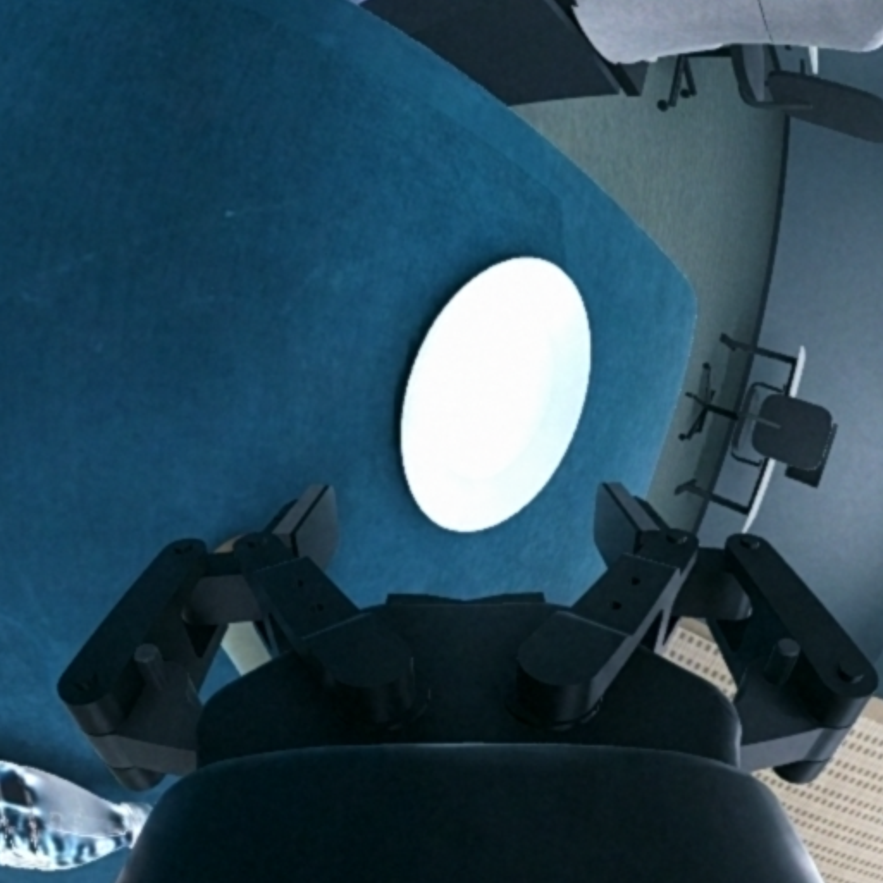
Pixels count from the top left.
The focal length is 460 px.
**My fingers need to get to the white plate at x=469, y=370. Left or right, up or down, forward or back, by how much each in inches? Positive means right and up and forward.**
(0.1, 0.9, 6.5)

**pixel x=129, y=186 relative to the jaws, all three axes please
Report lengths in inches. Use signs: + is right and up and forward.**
(-5.2, 4.8, 0.4)

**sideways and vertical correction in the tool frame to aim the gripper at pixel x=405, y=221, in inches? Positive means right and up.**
(-1.3, 4.5)

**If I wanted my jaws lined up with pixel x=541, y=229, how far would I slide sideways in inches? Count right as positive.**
2.2

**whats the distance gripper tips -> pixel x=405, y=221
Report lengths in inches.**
6.4

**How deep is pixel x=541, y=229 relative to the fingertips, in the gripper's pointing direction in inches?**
7.8

